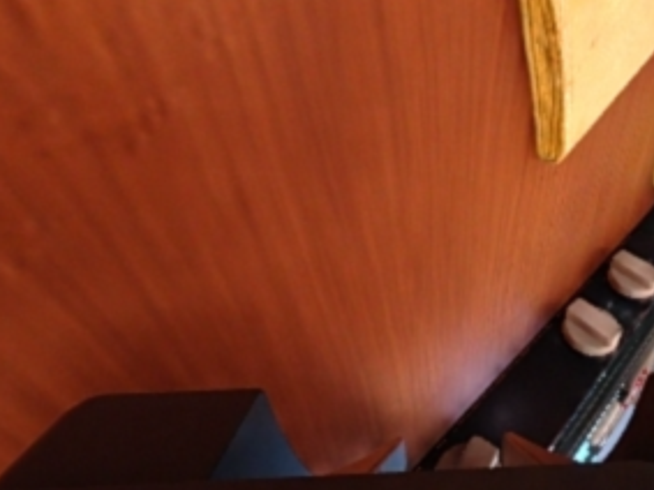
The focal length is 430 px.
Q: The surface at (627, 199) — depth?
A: ~0.202 m
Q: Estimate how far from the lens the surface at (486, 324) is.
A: ~0.155 m
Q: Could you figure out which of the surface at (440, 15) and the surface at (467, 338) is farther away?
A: the surface at (467, 338)
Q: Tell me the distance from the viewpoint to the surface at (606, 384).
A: ~0.169 m
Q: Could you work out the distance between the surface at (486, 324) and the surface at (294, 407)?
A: ~0.083 m
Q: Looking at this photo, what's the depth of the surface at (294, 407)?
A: ~0.108 m
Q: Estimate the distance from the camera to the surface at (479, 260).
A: ~0.129 m
